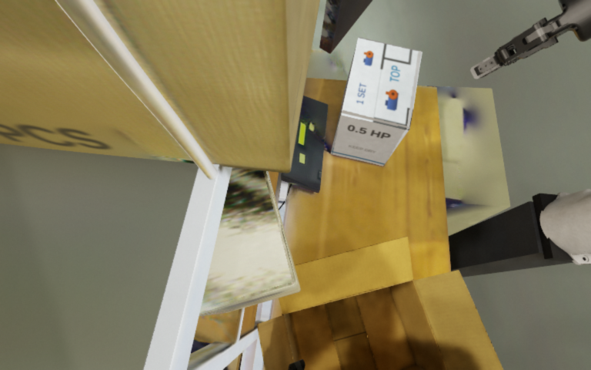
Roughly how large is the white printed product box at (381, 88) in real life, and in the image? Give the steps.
Physical span: about 36.9 cm
Opposite edges: (365, 161), (391, 44)
Span in the image = sqrt((391 - 365)^2 + (161 - 44)^2) = 120 px
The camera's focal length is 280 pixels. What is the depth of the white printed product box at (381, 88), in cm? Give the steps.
Distance = focal length * physical span / span in the image = 280 * 36.9 / 120 = 86.1 cm
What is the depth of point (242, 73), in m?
0.155
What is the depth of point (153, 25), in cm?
13.2
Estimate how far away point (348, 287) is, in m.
0.636
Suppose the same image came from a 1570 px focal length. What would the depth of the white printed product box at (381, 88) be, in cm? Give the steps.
Distance = focal length * physical span / span in the image = 1570 * 36.9 / 120 = 482.8 cm
